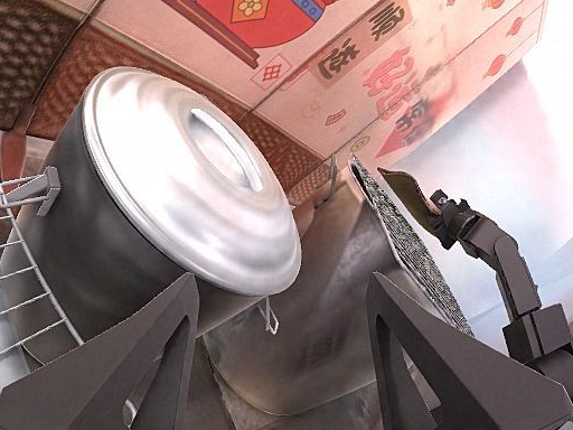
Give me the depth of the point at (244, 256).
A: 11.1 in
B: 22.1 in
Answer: A
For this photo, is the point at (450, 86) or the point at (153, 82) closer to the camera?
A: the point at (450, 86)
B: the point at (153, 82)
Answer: B
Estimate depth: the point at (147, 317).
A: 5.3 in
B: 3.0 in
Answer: B
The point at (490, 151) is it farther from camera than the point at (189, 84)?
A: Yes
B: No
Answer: A
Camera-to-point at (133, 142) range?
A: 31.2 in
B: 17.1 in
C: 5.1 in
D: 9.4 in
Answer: D
